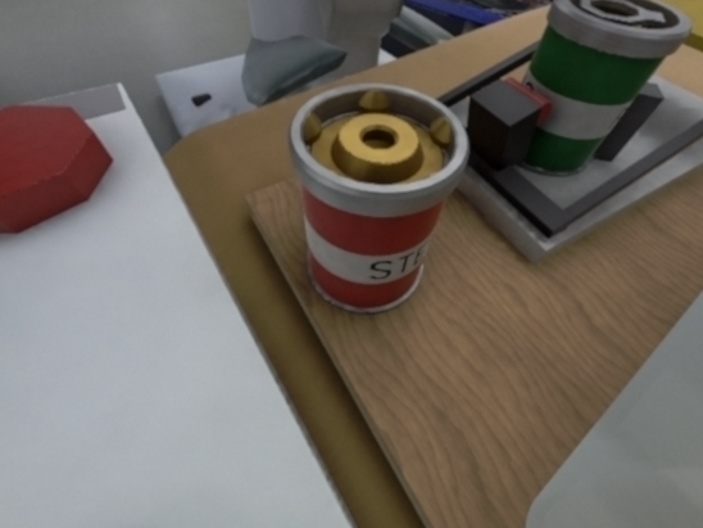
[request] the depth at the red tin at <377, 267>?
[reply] 4.4 in
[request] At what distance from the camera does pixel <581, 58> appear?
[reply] 4.9 in
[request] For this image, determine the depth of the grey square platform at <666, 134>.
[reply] 7.6 in
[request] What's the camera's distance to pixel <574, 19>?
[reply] 4.7 in
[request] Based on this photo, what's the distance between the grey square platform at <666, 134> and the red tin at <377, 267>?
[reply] 8.8 in
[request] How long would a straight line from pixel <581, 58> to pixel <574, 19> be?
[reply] 0.6 in
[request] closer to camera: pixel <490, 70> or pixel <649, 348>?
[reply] Pixel <649, 348>
